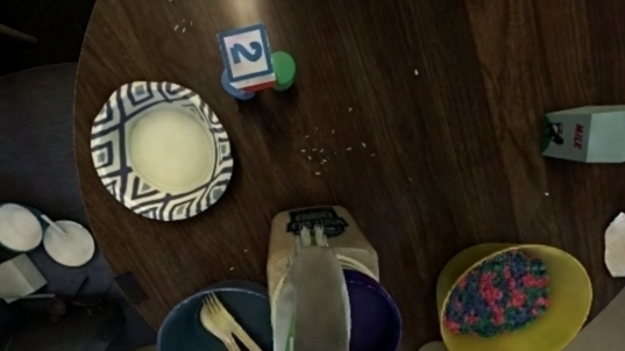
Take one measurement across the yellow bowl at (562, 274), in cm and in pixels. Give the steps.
Actual size ≈ 18.4 cm
Edges: (437, 307), (589, 307)
Size in the image = 589 - 437 = 152 px
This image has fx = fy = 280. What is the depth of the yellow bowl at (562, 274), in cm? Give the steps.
Depth = focal length * actual size / size in the image = 280 * 18.4 / 152 = 33.9 cm
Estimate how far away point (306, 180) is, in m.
0.35
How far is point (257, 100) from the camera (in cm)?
32.4
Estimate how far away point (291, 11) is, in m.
0.30
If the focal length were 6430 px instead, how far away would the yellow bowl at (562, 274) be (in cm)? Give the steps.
Depth = focal length * actual size / size in the image = 6430 * 18.4 / 152 = 778.4 cm
